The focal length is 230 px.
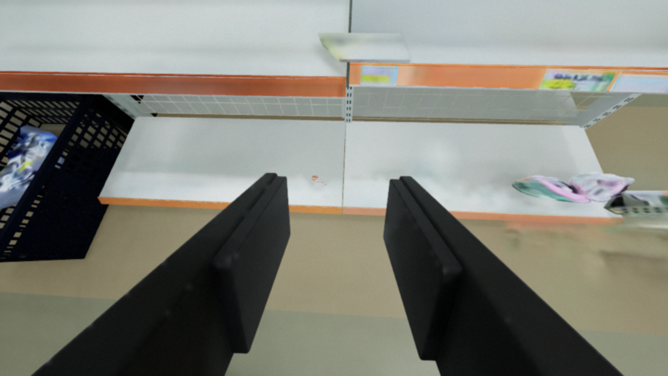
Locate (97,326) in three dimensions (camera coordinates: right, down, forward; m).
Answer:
(-0.025, 0.015, 0.024)

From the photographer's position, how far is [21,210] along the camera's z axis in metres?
0.646

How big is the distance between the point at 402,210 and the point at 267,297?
0.129 ft

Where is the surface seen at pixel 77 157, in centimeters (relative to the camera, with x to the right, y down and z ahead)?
(-114.6, -13.6, 101.7)

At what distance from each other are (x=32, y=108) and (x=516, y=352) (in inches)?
57.50

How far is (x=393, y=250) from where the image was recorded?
66 mm

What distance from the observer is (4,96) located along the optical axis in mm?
817

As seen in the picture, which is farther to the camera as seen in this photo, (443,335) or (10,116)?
(10,116)

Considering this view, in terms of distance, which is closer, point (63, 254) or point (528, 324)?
point (528, 324)

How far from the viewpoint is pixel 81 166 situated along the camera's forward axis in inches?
31.89

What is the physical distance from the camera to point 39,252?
859 millimetres

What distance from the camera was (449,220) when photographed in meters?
0.047

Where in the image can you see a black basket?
(69, 236)

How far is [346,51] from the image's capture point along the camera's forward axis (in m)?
0.343

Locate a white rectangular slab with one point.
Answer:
(359,52)

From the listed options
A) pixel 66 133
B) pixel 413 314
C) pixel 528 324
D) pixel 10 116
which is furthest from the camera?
pixel 10 116

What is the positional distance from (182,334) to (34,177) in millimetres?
1088

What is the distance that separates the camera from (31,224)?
682 mm
